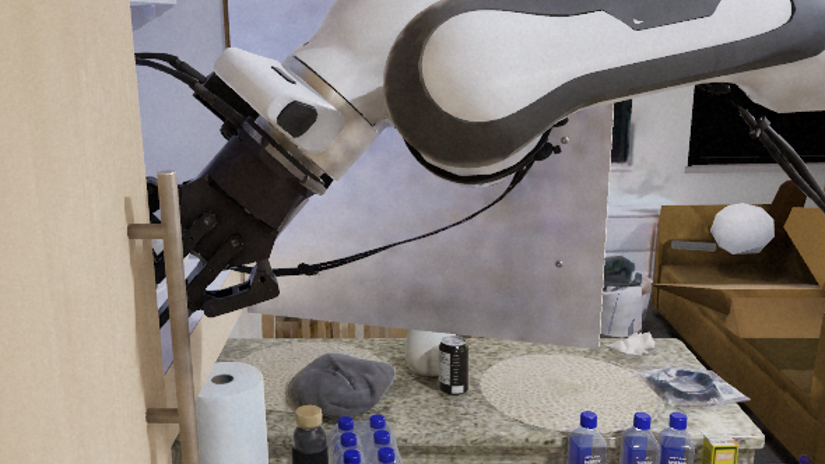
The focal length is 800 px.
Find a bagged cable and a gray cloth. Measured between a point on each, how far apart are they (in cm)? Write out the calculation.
Bagged cable: at (687, 393), depth ≈ 167.7 cm
Gray cloth: at (362, 389), depth ≈ 167.9 cm
Difference across the image ≈ 68.4 cm
Depth difference = 167.9 - 167.7 = 0.2 cm
Straight-line distance = sqrt(difference across the image^2 + depth difference^2) = sqrt(68.4^2 + 0.2^2) = 68.4 cm
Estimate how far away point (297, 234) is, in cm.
91.8
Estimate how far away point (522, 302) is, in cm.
84.4
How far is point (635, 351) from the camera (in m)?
1.926
